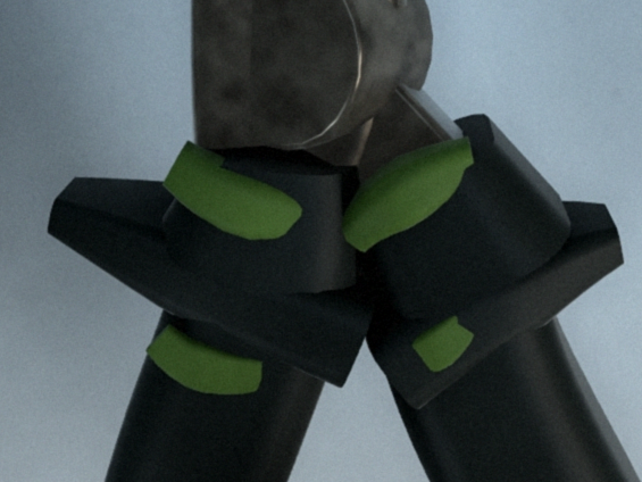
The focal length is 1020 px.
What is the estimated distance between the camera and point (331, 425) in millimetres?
136

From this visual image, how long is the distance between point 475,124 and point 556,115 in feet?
0.17

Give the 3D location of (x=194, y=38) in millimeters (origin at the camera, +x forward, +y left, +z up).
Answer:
(66, 8, 13)

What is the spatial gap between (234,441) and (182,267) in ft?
0.04

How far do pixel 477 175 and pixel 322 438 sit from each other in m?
0.08

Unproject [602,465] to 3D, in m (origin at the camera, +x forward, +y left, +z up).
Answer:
(0.072, -0.020, -0.016)

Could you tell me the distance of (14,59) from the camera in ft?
0.40

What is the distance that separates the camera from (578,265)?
0.07 metres

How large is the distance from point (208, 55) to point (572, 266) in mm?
28

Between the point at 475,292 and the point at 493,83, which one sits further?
the point at 493,83

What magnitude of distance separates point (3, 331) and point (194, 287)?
7.4cm

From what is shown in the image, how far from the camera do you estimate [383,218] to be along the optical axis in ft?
0.21

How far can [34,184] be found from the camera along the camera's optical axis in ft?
0.42

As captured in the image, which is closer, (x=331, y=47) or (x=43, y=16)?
(x=331, y=47)

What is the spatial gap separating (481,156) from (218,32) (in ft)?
0.06

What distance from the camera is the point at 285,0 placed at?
6.3 cm

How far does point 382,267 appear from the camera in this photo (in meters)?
0.07

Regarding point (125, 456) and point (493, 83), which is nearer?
point (125, 456)

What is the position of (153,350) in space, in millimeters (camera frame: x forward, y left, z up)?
(70, 11, -7)

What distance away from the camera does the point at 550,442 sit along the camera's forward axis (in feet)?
0.23

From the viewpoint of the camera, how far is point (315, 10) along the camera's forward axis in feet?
0.20
